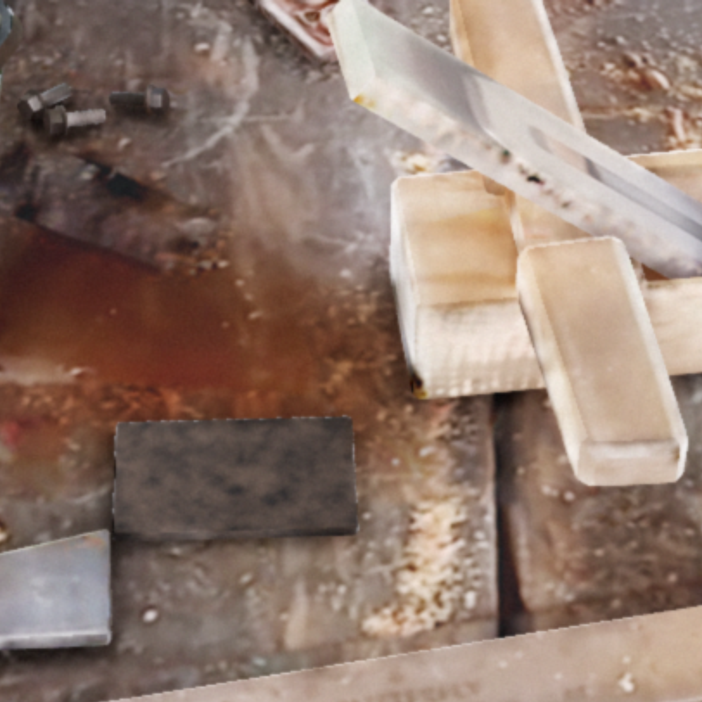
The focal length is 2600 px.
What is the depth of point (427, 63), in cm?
85.1
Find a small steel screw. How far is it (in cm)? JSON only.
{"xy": [154, 95], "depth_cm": 101.6}
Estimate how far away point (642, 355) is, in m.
0.842
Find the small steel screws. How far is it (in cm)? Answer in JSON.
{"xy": [52, 121], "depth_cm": 100.7}
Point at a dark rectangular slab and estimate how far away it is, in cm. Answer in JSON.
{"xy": [201, 467], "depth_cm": 88.5}
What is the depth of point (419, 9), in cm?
106.9
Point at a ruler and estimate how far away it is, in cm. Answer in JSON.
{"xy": [676, 659], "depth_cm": 82.8}
